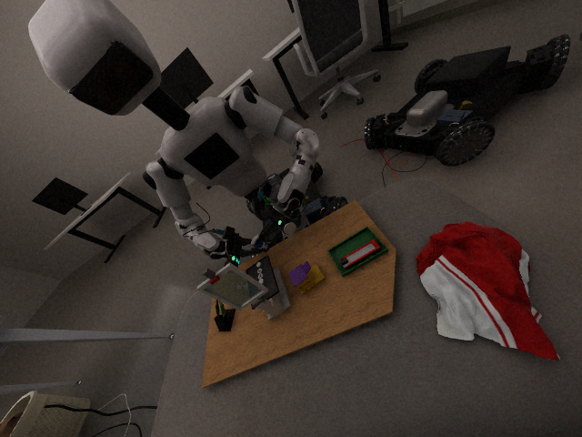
Q1. What distance separates the magnifier stand at (266,296) from the camera? Use m.
A1. 0.453 m, roughly.

Q2. So is the holder at (225,323) further from the camera than 0.2 m, would you say?
A2. Yes

Q3. Is the long red box at (376,249) less than 1 m away from where the picture was taken?
A3. Yes

Q4. Which of the point at (379,324) and the light-brown slab at (247,350) is the camera farther from?
A4. The light-brown slab at (247,350), I'd say.

Q5. What's the depth to the waste bin at (302,282)? Use m.
A5. It's about 0.439 m away.

